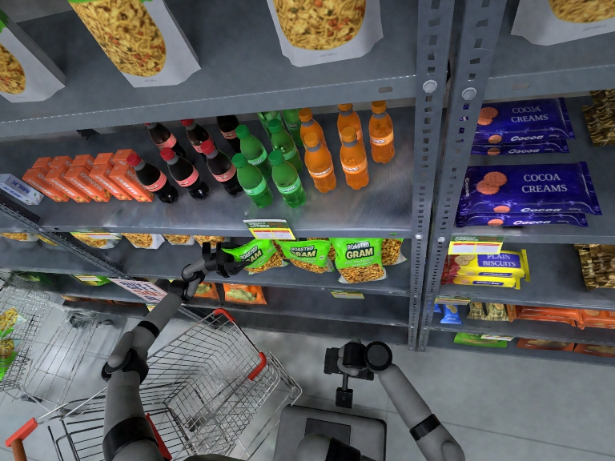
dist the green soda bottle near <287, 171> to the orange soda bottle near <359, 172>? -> approximately 16.0 cm
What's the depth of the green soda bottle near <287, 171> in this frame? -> approximately 72.9 cm
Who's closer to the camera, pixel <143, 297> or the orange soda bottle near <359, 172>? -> the orange soda bottle near <359, 172>
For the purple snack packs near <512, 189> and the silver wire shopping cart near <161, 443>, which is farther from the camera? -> the silver wire shopping cart
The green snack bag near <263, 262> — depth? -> approximately 107.4 cm
